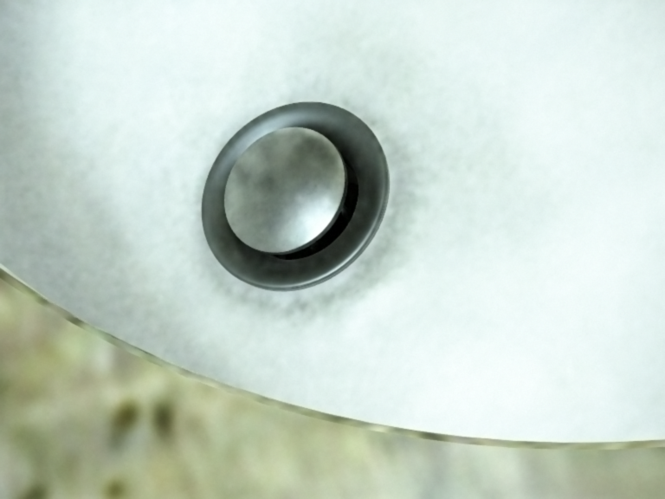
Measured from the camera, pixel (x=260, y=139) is 51 centimeters away.
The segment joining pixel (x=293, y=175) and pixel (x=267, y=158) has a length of 1 centimeter.
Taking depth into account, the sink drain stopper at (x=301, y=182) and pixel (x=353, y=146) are 2 centimeters apart.
